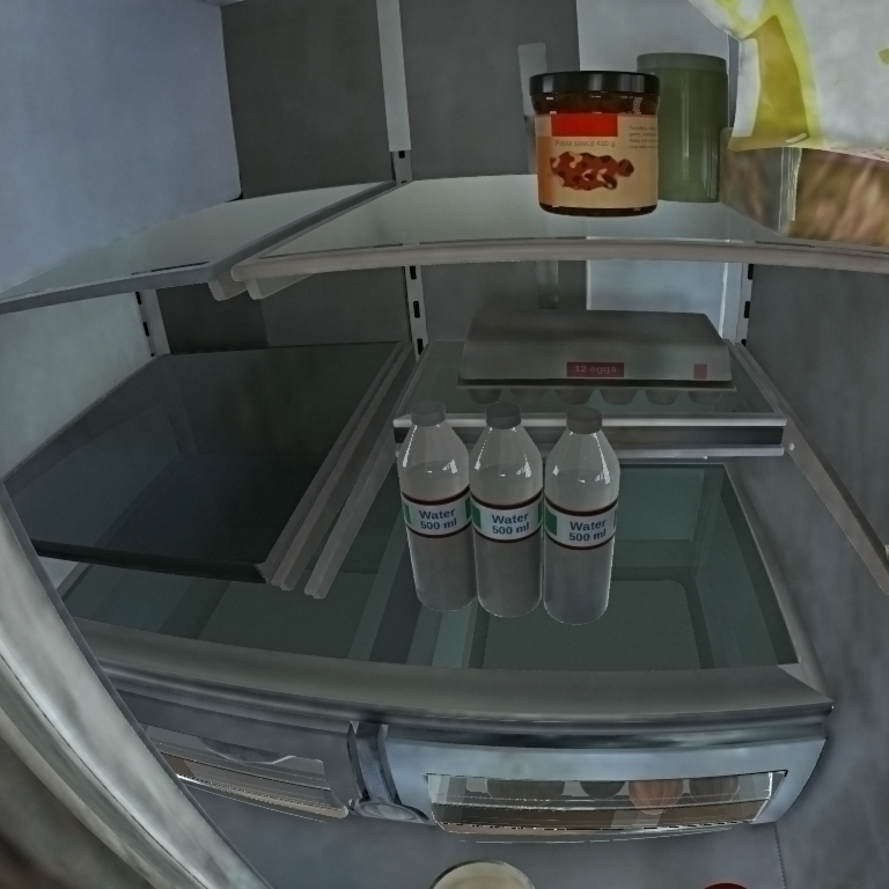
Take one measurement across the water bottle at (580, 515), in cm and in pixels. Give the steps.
Real span ~ 6.1 cm
Edges: (544, 513), (616, 517)
Span in pixels = sqrt((616 - 544)**2 + (517 - 513)**2) = 72 px
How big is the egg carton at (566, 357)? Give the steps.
Real span ~ 23.7 cm
Edges: (461, 357), (728, 357)
Span in pixels = 728 - 461 = 267 px
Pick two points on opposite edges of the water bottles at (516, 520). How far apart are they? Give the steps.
Real span ~ 6.1 cm
Edges: (472, 520), (542, 520)
Span in pixels = 542 - 472 = 70 px
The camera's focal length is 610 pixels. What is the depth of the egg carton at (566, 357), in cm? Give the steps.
Depth = focal length * real span / span in pixels = 610 * 23.7 / 267 = 54.1 cm
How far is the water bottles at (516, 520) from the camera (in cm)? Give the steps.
Depth = focal length * real span / span in pixels = 610 * 6.1 / 70 = 53.2 cm
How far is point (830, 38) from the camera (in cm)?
16.9
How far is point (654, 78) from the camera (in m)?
0.28
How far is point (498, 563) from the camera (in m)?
0.53
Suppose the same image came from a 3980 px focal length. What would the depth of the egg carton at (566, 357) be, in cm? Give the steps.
Depth = focal length * real span / span in pixels = 3980 * 23.7 / 267 = 353.3 cm
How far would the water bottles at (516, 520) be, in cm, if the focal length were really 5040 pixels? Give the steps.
Depth = focal length * real span / span in pixels = 5040 * 6.1 / 70 = 439.2 cm
